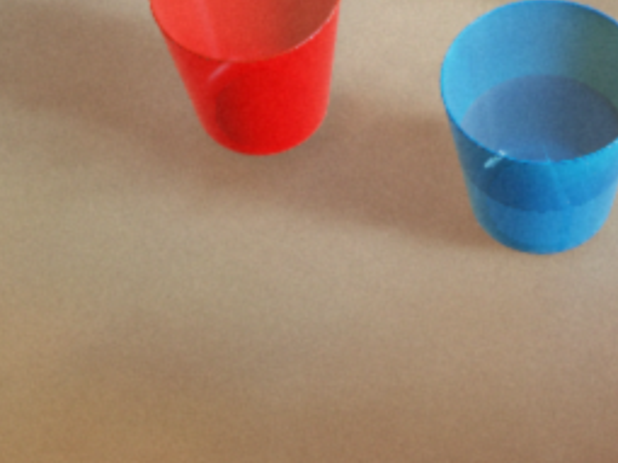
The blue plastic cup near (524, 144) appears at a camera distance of 86.4 cm.
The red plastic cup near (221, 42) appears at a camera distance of 93.4 cm.
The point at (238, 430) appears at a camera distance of 85.2 cm.
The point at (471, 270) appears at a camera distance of 88.4 cm.
